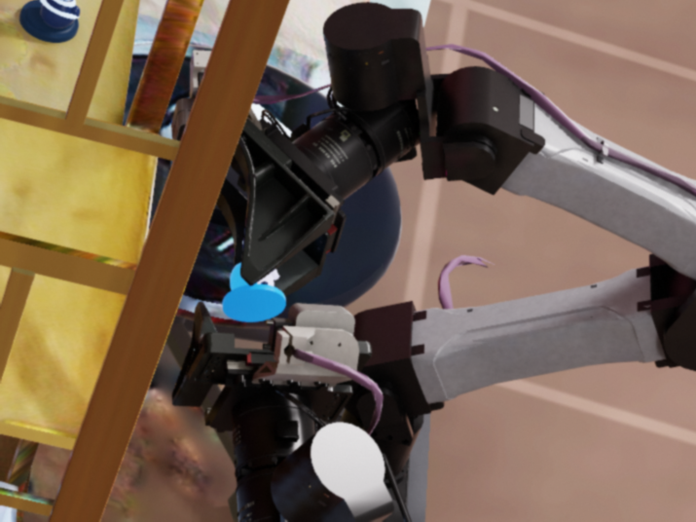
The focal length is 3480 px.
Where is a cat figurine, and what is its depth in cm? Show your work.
Location: (63, 16)
Endpoints: (40, 7), (78, 7)
Apparent size = 78 - 40 = 38 px
Real size ≈ 2.9 cm
Depth = focal length × real size / apparent size = 3480 × 2.9 / 38 = 265.6 cm
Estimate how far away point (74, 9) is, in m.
2.622
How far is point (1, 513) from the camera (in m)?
2.623
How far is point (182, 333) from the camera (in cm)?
330.1
